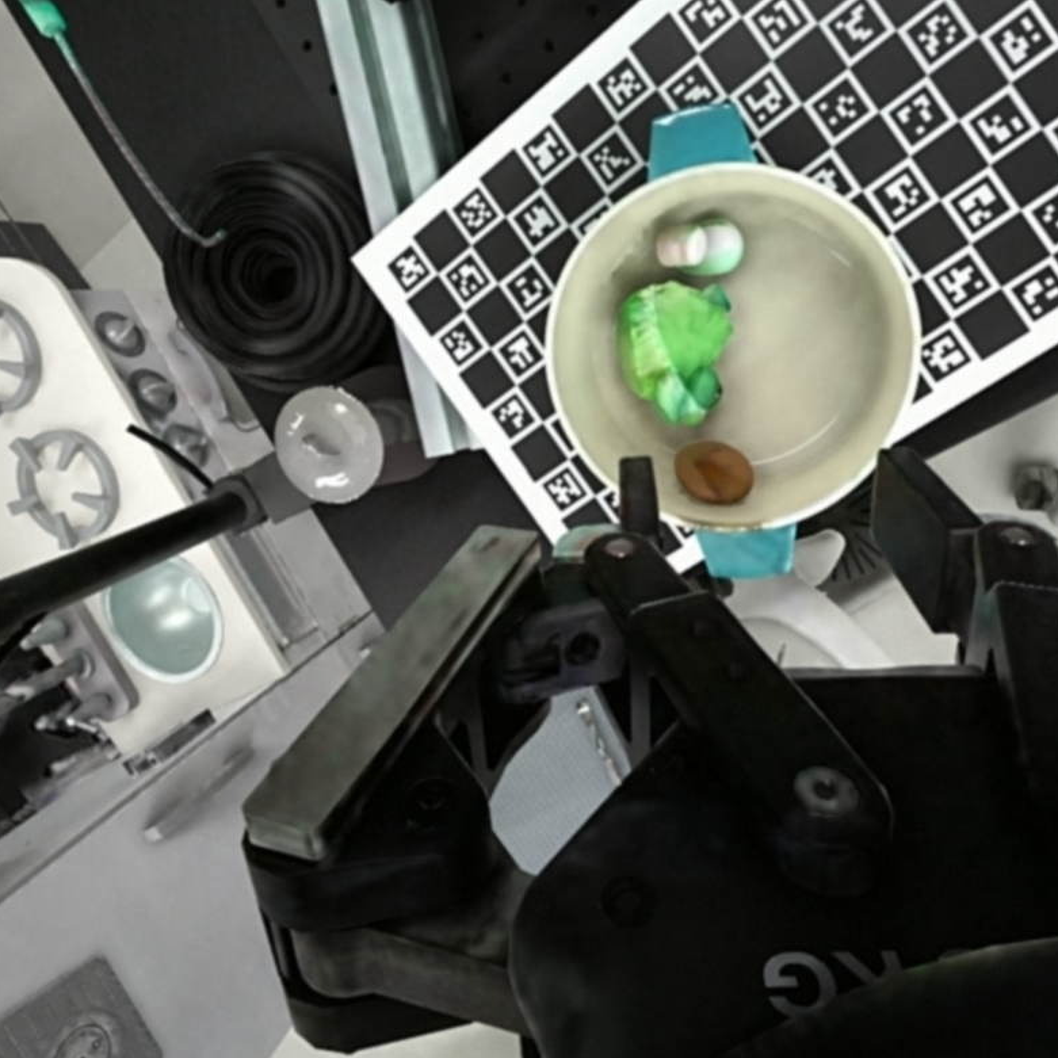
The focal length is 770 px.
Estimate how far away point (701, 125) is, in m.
0.250
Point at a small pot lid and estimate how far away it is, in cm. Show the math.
Position in the image: (323, 443)
Edges: (329, 387), (329, 502)
Size in the image = 502 - 387 = 115 px
Physical size ~ 5.4 cm
Depth = focal length * physical size / size in the image = 770 * 5.4 / 115 = 36.2 cm
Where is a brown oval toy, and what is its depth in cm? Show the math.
Position in the image: (728, 480)
Edges: (674, 472), (754, 472)
Size in the image = 754 - 674 = 80 px
Physical size ~ 3.1 cm
Depth = focal length * physical size / size in the image = 770 * 3.1 / 80 = 29.8 cm
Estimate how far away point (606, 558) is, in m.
0.121
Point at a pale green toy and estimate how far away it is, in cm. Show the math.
Position in the image: (710, 258)
Edges: (657, 247), (743, 247)
Size in the image = 743 - 657 = 86 px
Physical size ~ 3.4 cm
Depth = focal length * physical size / size in the image = 770 * 3.4 / 86 = 30.4 cm
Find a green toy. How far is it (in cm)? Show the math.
Position in the image: (680, 352)
Edges: (667, 425), (677, 283)
Size in the image = sqrt((677 - 667)**2 + (425 - 283)**2) = 142 px
Physical size ~ 5.4 cm
Depth = focal length * physical size / size in the image = 770 * 5.4 / 142 = 29.3 cm
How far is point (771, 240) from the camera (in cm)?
30.5
